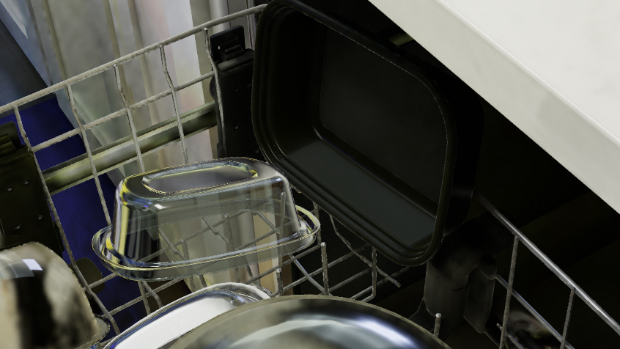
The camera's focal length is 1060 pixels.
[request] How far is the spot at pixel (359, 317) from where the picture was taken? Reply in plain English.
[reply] The spot at pixel (359, 317) is at a depth of 67.5 centimeters.
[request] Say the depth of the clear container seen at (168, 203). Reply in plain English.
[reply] The estimated depth of the clear container seen at (168, 203) from the camera is 80.1 centimeters.
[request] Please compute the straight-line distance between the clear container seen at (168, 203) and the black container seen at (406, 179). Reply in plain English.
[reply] The real-world distance between the clear container seen at (168, 203) and the black container seen at (406, 179) is approximately 18.3 centimeters.
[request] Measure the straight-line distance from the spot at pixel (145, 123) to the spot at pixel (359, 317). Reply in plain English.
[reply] The actual distance between the spot at pixel (145, 123) and the spot at pixel (359, 317) is close to 67.0 centimeters.
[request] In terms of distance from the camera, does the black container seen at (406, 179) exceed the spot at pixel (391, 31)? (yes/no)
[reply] No
